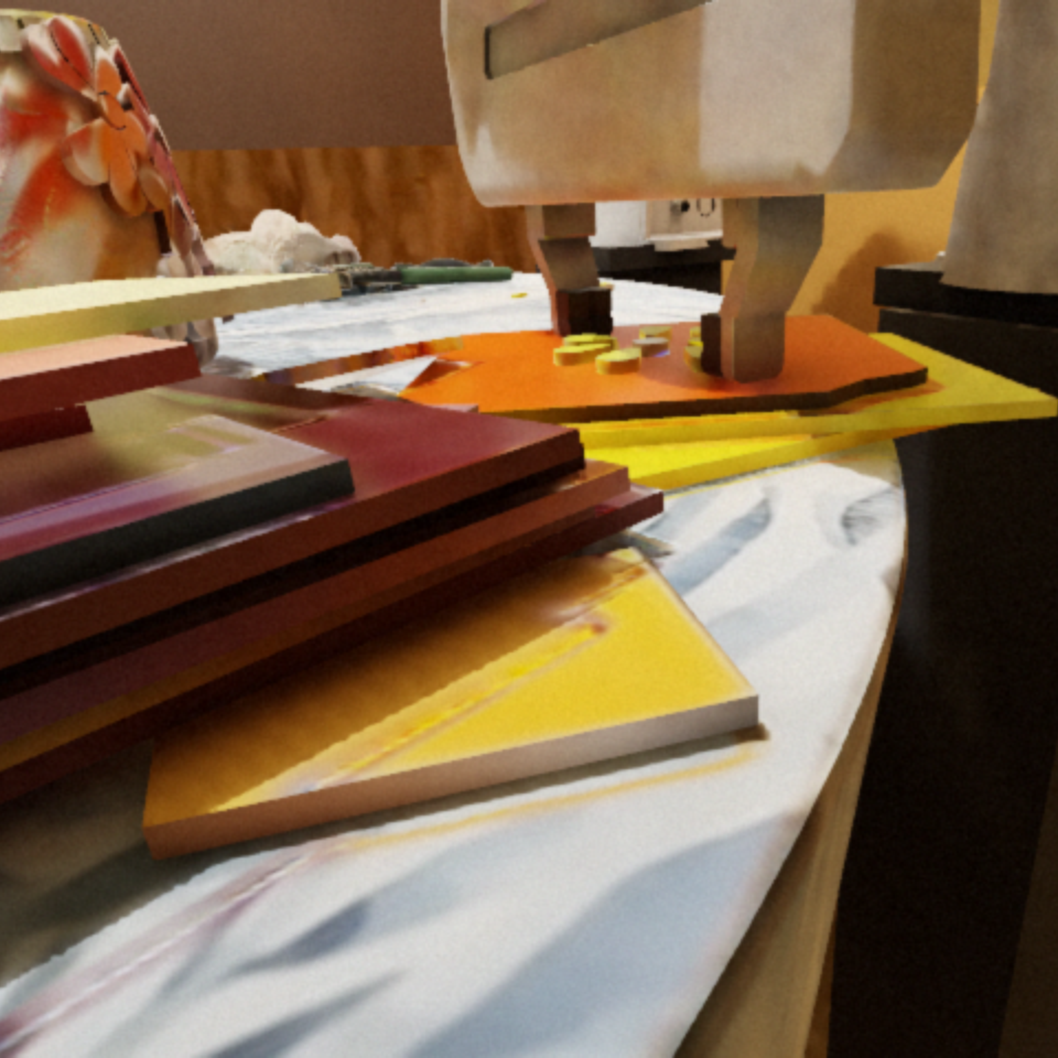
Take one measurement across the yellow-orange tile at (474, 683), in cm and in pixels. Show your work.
Real size ≈ 7.0 cm
Endpoints: (152, 756), (707, 631)
Size in the image = √((707 - 152)² + (756 - 631)²) = 569 px
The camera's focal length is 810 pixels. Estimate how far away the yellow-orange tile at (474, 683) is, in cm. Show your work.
Distance = focal length × real size / size in the image = 810 × 7.0 / 569 = 10.0 cm
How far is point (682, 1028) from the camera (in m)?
0.066
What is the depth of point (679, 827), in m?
0.086
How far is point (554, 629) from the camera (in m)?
0.116
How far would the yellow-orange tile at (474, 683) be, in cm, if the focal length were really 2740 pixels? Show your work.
Distance = focal length × real size / size in the image = 2740 × 7.0 / 569 = 33.7 cm
